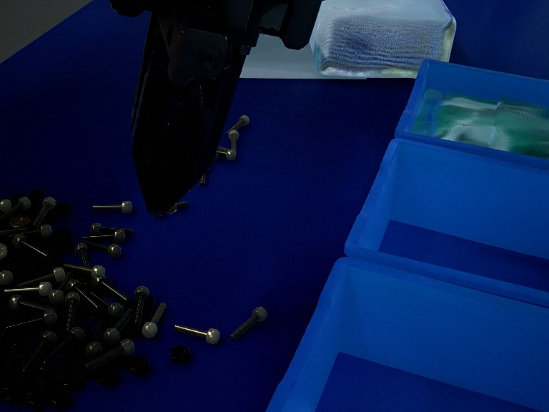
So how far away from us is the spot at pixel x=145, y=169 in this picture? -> 9.6 in
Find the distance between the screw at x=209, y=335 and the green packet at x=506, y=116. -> 8.2 in
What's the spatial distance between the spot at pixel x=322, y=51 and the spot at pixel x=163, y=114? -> 11.4 in
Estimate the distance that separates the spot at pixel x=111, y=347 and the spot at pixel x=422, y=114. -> 8.3 in
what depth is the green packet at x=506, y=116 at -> 15.8 in
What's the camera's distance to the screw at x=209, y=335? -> 12.0 in
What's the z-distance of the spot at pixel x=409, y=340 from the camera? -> 11.4 in
